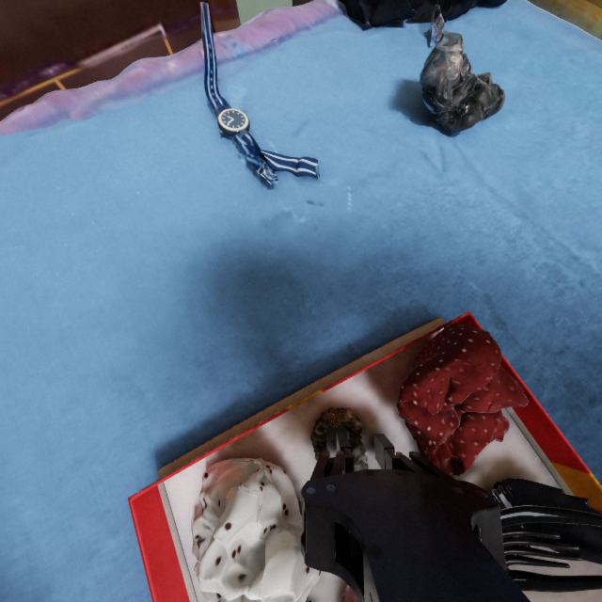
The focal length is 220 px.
Input: how much left or right till im lined up with the watch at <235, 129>
(in metres) Reply in plain English.
Output: About 0.125 m to the left.
Input: What's the distance between the gripper's fingertips and the surface at <388, 88> (metres)? Reply in plain English.
Output: Roughly 0.438 m.
Input: How much farther forward along the tool axis is the watch than the fingertips (metres)? Reply in plain English.
Output: Roughly 0.052 m.
Input: In the eye-in-hand camera, how far vertically is the watch from the gripper's approach line (metres)? Reply in plain English.
Output: Moving 0.327 m up aligns it.
Input: From the tips of the fingers, how far is it to the surface at <518, 174> (metres)? Reply in plain English.
Output: approx 0.351 m
Input: how far ahead of the gripper tips is the surface at <372, 176> along its axis
(in metres) Reply in plain English.
Output: Still 0.058 m.
Input: Need the left-right offset of the surface at <372, 176> wrt the fingertips. (in metres) Reply in plain English.
Output: Around 0.037 m to the right.
